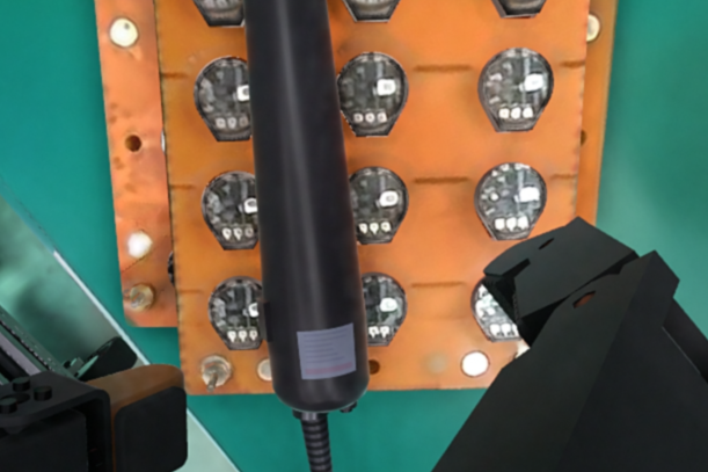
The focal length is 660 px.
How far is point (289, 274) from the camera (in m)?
0.218
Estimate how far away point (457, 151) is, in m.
0.240
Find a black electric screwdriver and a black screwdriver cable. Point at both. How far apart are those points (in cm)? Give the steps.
Black electric screwdriver: at (289, 188), depth ≈ 21.3 cm
Black screwdriver cable: at (316, 455), depth ≈ 24.0 cm
Difference in the image plane ≈ 9.5 cm
Depth difference = 24.0 − 21.3 = 2.7 cm
Distance = √(difference in the image plane² + depth difference²) = √(9.5² + 2.7²) = 9.9 cm
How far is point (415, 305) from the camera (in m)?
0.255
